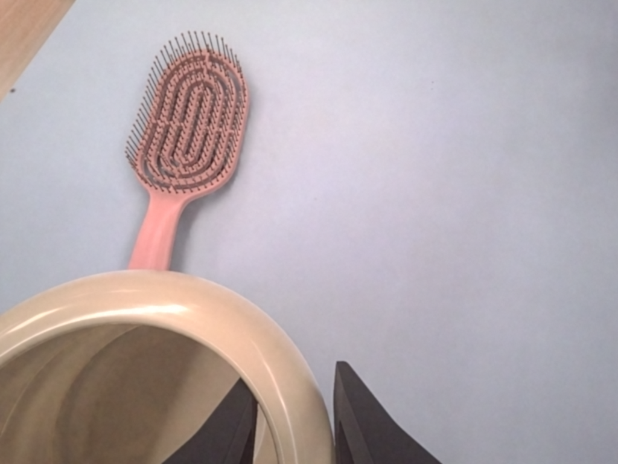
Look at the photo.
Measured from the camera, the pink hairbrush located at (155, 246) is 23.4 centimeters away.
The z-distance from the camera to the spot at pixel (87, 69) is 30.5 centimeters.
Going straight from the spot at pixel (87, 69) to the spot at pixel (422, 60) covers 26.9 centimeters.
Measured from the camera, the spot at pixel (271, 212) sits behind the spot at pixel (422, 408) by 3.8 centimeters.
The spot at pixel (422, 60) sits 32.1 centimeters from the camera.
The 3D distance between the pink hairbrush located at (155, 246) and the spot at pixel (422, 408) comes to 18.8 centimeters.
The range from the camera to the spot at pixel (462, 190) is 28.3 centimeters.
